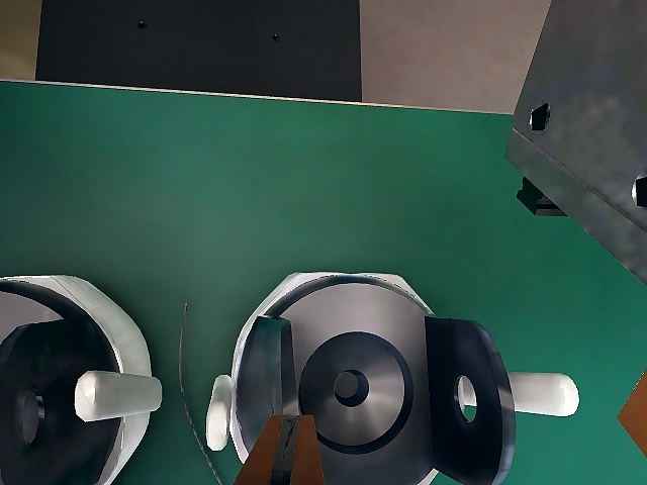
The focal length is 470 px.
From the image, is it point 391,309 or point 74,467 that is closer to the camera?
point 74,467

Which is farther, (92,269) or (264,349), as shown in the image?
(92,269)

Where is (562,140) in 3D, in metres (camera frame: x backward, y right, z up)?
(-0.074, 0.038, 0.016)

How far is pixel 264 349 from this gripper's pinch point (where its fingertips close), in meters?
0.064

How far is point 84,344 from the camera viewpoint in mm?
200

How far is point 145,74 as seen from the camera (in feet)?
2.230

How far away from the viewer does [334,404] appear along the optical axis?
0.229 meters

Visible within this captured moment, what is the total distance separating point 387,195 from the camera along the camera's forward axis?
0.316 m

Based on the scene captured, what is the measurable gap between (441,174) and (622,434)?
8.48 inches

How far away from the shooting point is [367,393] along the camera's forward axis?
0.766 ft

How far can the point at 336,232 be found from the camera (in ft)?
1.001

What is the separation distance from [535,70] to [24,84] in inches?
12.05

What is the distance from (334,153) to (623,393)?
0.258 metres

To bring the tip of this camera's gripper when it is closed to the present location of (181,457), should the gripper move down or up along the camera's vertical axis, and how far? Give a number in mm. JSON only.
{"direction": "down", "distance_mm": 55}

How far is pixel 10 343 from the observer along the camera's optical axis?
151 millimetres

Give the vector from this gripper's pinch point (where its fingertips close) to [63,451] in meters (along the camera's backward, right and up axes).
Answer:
(-0.028, -0.086, -0.010)

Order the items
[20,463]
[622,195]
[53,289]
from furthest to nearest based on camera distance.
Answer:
[53,289]
[20,463]
[622,195]

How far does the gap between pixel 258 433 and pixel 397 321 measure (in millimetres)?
82

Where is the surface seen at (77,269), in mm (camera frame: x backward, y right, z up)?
(-274, -144, -16)

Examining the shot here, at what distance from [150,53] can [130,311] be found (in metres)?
0.537

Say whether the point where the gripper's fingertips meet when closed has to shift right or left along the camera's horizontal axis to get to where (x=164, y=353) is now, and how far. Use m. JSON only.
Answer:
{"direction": "left", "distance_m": 0.084}

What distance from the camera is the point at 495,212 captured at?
328 mm

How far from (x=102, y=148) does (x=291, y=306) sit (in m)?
0.163

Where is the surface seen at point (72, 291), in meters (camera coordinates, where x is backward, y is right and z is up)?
(-0.220, -0.118, -0.023)

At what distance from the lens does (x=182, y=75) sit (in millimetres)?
689

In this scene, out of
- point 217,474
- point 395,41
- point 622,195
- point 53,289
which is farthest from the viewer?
point 395,41

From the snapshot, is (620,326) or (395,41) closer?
(620,326)
